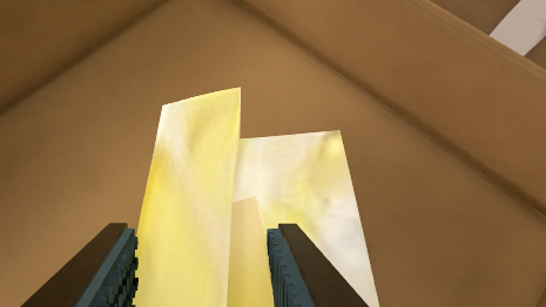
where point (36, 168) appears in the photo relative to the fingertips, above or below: Above.
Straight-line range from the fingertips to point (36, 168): 19.7 cm.
